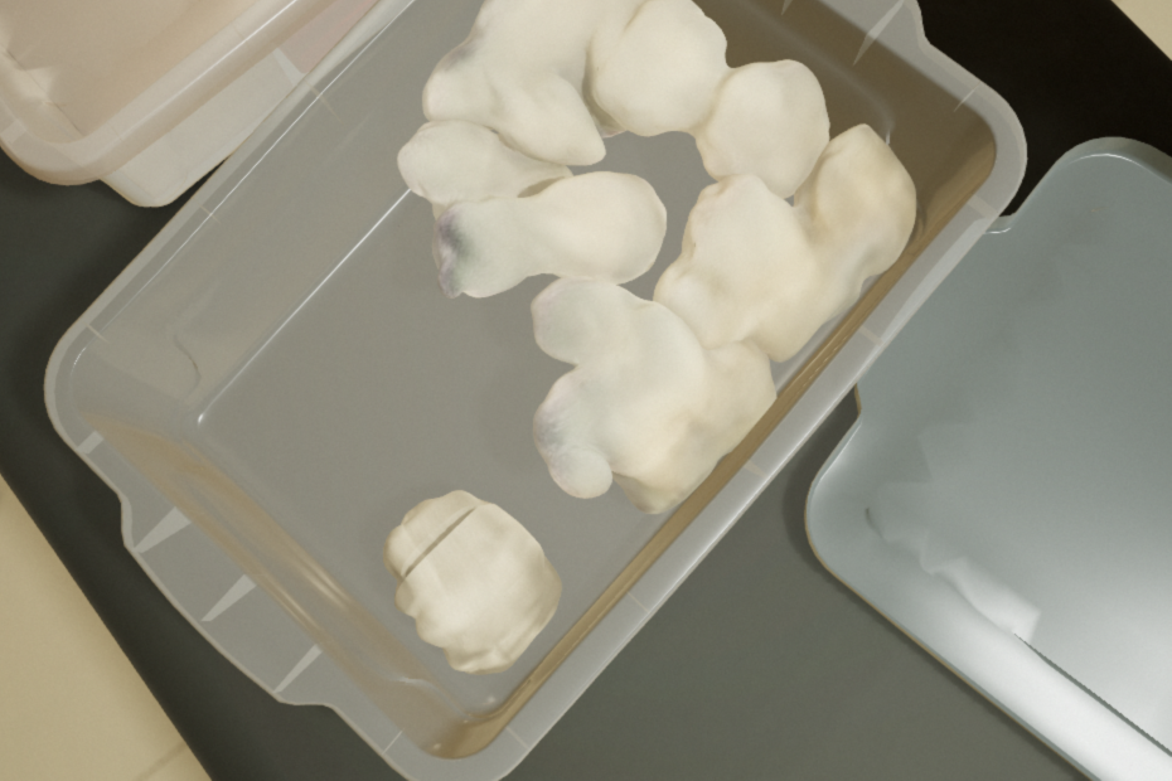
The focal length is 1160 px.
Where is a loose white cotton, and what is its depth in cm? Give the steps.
Location: (589, 88)
Edges: (457, 46), (825, 102)
Span in the image = √((825 − 457)² + (102 − 46)²) = 372 px
Real span ≈ 17.9 cm
Distance from the camera = focal length × real span ÷ span in the image = 1160 × 17.9 ÷ 372 = 55.8 cm
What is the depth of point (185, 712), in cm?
61.0
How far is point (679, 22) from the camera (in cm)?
56.3
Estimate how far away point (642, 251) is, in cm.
55.0
